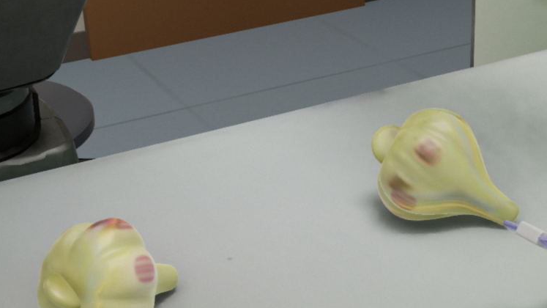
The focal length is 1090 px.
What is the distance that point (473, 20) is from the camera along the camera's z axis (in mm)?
1128

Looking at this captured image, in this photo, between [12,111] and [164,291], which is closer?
[164,291]

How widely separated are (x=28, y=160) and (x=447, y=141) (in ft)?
0.981

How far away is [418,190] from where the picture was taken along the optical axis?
579 mm

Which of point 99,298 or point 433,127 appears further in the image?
point 433,127

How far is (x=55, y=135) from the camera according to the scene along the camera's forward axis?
0.760 m

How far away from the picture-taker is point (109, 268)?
0.480 m

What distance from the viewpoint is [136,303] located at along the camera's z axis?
487mm

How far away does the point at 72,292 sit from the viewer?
19.07 inches

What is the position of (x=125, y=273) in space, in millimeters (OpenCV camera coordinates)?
(-65, 52, 481)

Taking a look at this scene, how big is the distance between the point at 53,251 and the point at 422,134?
0.206m

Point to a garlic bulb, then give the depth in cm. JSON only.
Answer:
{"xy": [84, 276], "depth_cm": 48.3}

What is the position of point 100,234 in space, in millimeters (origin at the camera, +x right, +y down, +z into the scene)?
(-77, 36, 489)

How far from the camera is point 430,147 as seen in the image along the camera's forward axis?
0.576 m

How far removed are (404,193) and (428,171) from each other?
1.8 centimetres

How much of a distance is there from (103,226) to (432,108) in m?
0.208

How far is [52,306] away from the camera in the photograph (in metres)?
0.493

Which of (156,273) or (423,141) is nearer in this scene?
(156,273)
